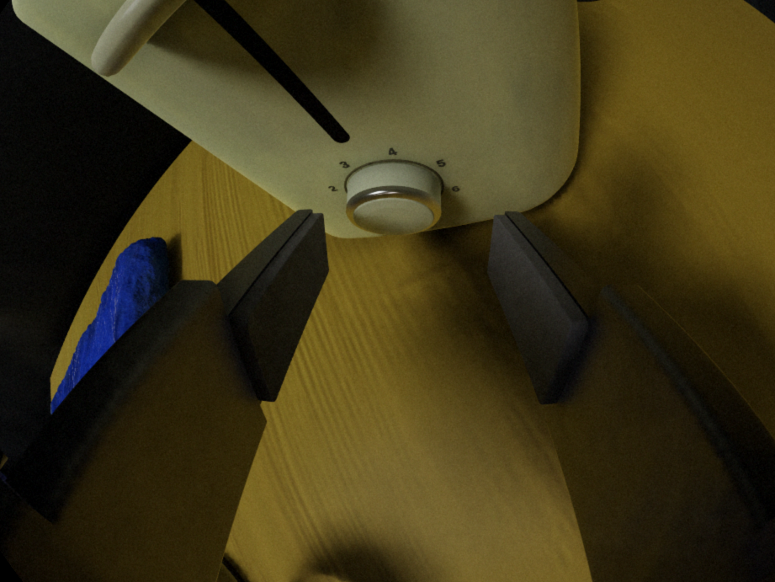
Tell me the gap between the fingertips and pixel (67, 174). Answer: Around 35.3 cm, I'd say.
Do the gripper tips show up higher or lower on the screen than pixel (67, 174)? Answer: In the picture, the gripper tips appear lower than pixel (67, 174).
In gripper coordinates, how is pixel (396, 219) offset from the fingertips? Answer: 0.3 cm to the left, 0.4 cm up and 0.8 cm forward, relative to the hand.
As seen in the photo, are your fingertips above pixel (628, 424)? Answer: Yes.
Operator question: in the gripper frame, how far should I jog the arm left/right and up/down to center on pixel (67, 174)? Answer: The sideways and vertical offset from the gripper's axis to pixel (67, 174) is 32.7 cm to the left and 3.0 cm up.
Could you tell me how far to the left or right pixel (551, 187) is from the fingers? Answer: It comes to 4.9 cm to the right.
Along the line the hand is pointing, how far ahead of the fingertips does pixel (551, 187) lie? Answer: 2.5 cm more.
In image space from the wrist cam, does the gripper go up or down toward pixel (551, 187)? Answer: Needs to go up.
